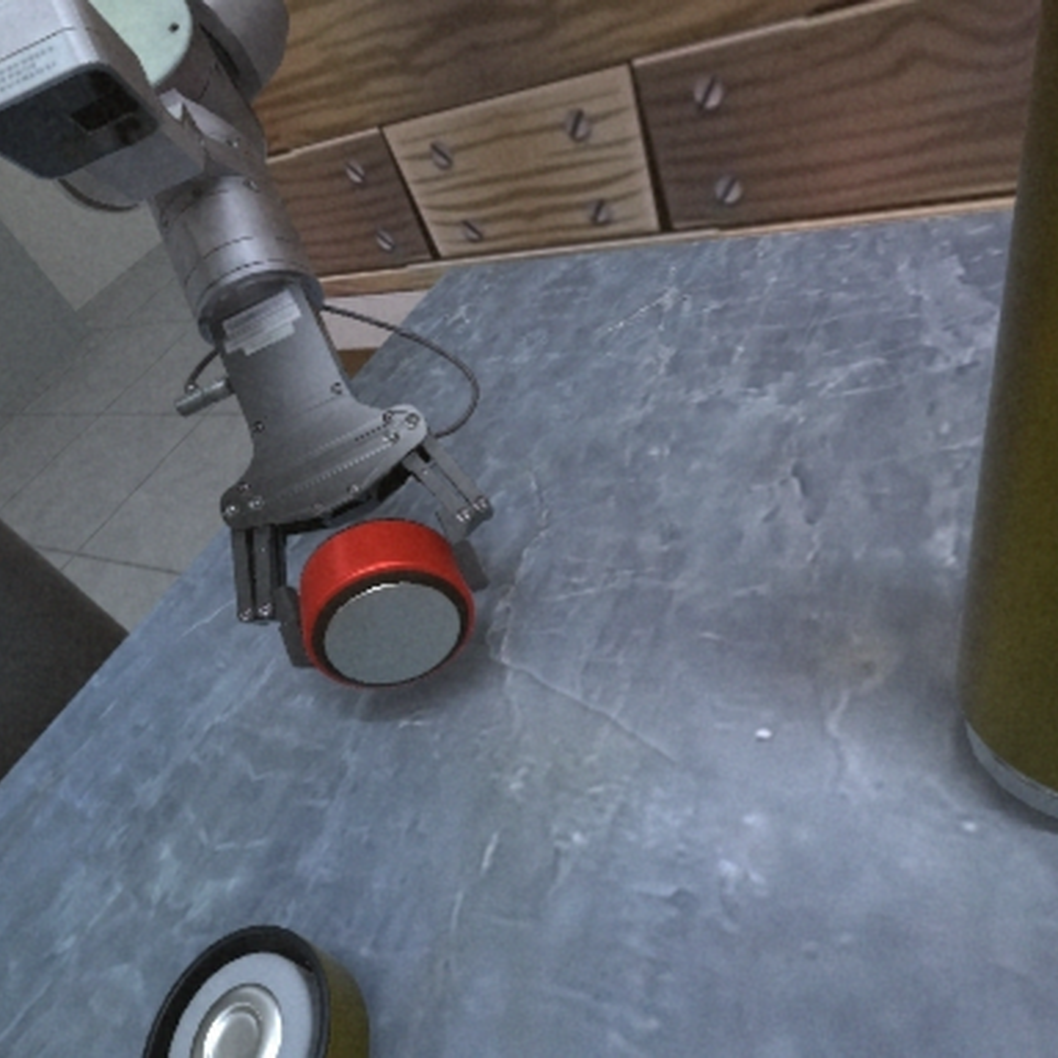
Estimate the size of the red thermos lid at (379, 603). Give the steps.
Real size ~ 6.3 cm
Edges: (300, 611), (470, 594)
Size in the image = sqrt((470 - 300)**2 + (611 - 594)**2) = 171 px
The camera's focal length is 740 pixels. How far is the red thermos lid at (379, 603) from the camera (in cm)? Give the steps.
Distance = focal length * real size / size in the image = 740 * 6.3 / 171 = 27.3 cm
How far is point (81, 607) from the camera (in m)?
0.481
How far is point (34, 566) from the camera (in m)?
0.454
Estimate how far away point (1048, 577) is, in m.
0.150
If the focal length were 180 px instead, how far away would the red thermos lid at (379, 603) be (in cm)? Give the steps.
Distance = focal length * real size / size in the image = 180 * 6.3 / 171 = 6.6 cm
